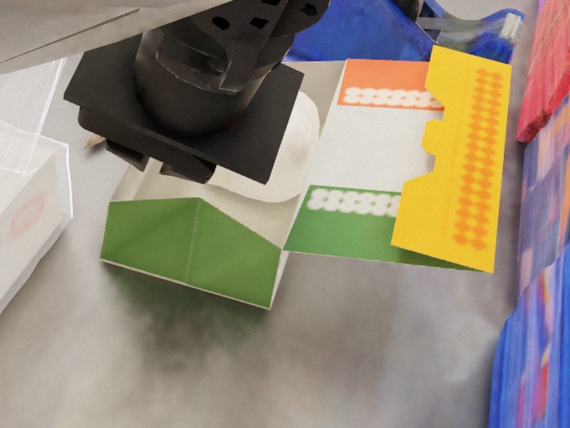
Input: Is the camera more than 30 cm away from point x=261, y=211?
Output: Yes
Input: Compared with point x=254, y=223, is point x=394, y=209 farther from the camera?
Output: No
Input: Tell me the distance from the viewpoint to point x=229, y=261. In centimeters, please. No need to be exact. Just the number.
Output: 42
